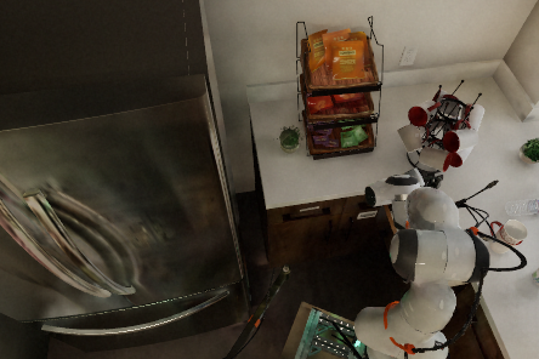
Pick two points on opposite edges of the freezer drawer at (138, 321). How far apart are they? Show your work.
Real size ≈ 85.6 cm
Edge pixels: (55, 338), (248, 300)
Apparent size = √((248 − 55)² + (338 − 300)²) = 197 px
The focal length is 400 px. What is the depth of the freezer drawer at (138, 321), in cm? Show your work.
Distance from the camera = focal length × real size ÷ apparent size = 400 × 85.6 ÷ 197 = 173.8 cm
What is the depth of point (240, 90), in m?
1.921
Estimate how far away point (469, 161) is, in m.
1.841
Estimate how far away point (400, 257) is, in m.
0.866
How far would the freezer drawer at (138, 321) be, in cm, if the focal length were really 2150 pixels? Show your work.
Distance from the camera = focal length × real size ÷ apparent size = 2150 × 85.6 ÷ 197 = 934.2 cm
